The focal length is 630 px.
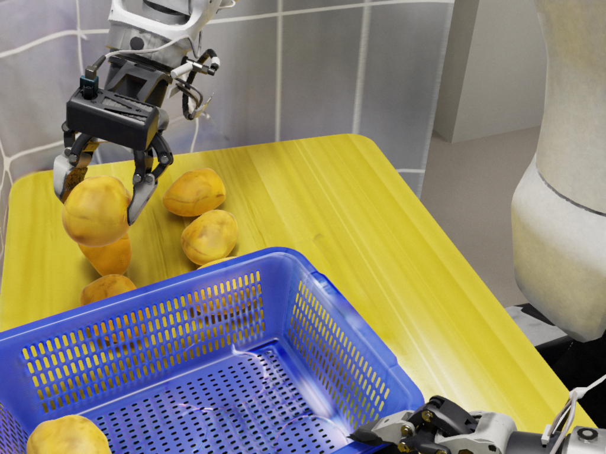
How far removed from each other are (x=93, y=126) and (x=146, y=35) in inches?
4.63

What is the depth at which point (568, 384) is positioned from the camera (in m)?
1.133

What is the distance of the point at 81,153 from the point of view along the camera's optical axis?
61.5cm

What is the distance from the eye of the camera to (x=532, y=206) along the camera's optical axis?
0.733m

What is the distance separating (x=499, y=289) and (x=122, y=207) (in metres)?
1.535

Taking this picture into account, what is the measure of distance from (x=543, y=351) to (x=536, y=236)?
0.586m

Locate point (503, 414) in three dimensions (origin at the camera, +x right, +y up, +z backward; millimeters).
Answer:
(141, -132, -444)

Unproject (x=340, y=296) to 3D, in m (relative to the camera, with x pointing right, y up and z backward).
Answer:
(0.038, -0.070, -0.633)

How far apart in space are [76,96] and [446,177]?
6.781 feet

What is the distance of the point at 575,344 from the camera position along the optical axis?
1117 mm

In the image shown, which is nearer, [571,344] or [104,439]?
[104,439]

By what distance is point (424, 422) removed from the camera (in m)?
0.482

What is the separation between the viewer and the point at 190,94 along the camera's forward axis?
62.2 cm

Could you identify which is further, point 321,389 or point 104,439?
point 321,389

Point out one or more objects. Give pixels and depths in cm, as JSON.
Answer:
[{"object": "blue plastic basket", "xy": [281, 269], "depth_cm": 69.3}, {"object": "potato", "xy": [102, 226], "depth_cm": 59.6}]

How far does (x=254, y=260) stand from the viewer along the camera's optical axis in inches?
26.61

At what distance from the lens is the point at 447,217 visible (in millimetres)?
2225

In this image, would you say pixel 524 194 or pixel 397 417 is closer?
pixel 397 417
